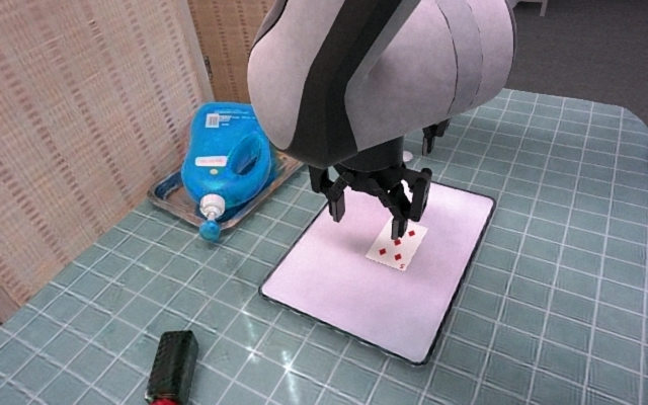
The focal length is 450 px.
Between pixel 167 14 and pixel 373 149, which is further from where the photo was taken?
pixel 167 14

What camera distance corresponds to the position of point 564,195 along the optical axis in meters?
0.667

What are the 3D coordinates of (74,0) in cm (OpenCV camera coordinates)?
(-32.3, -26.1, 58.7)

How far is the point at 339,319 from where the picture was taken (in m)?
0.536

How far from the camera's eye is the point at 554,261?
579 mm

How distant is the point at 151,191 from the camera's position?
728mm

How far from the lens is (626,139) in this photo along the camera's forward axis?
0.755 metres

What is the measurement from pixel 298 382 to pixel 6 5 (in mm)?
536

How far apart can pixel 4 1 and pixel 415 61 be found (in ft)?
1.669

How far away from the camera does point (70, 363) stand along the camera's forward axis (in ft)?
1.732

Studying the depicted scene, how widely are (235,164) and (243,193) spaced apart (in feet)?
0.170

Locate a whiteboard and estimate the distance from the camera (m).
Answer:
[395, 325], 0.524 m

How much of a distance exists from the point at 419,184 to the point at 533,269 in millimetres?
226

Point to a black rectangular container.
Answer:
(175, 356)

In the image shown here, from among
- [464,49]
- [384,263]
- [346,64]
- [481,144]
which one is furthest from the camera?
[481,144]

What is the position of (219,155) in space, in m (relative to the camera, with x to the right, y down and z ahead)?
(-0.162, -0.073, 0.701)

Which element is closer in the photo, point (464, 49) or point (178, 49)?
point (464, 49)

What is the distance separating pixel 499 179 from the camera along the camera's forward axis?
27.79 inches

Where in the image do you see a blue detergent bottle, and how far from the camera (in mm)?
(236, 145), 724 mm

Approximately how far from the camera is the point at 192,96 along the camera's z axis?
82.4 centimetres
